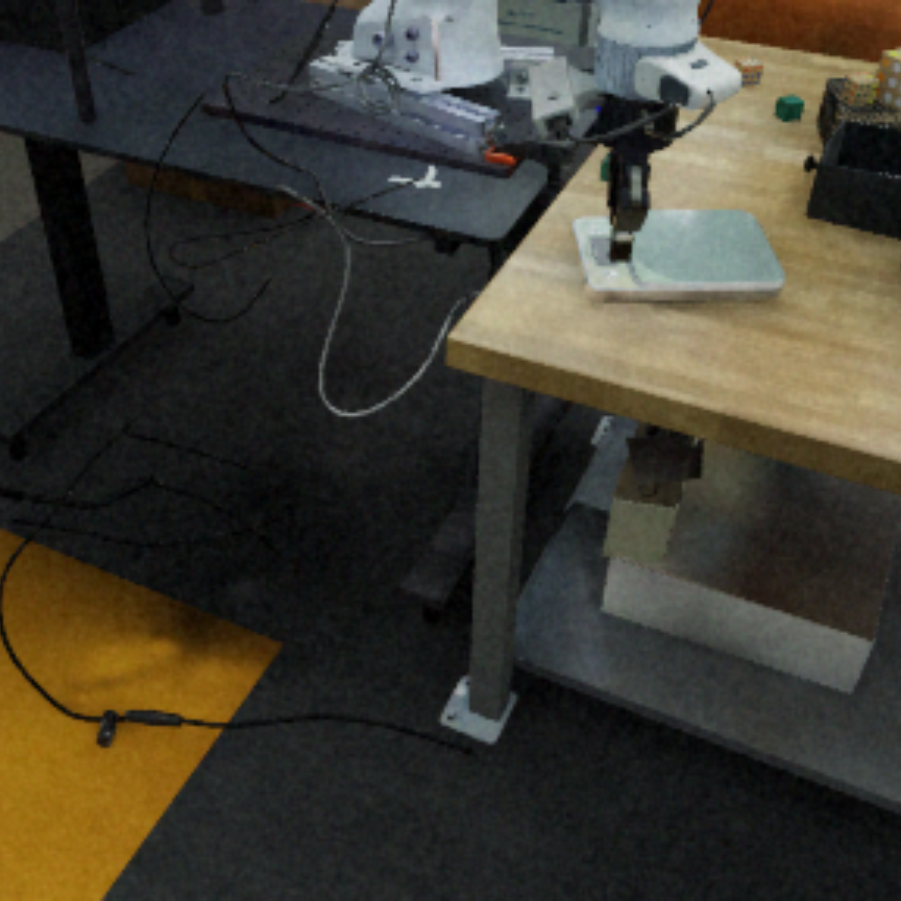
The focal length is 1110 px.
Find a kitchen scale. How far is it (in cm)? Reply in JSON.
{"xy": [692, 264], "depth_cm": 115.0}
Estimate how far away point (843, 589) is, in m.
1.492
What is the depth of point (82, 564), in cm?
186.7
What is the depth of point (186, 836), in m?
1.484
